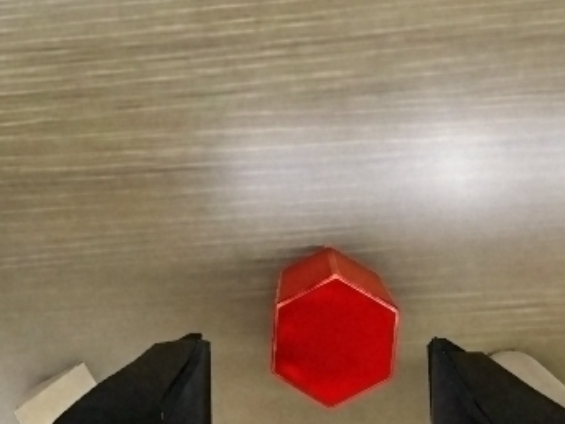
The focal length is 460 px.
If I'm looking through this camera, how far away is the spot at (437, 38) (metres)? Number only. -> 0.165
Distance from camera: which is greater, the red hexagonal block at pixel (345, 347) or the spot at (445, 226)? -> spot at (445, 226)
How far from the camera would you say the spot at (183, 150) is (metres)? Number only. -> 0.176
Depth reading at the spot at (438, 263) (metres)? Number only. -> 0.176
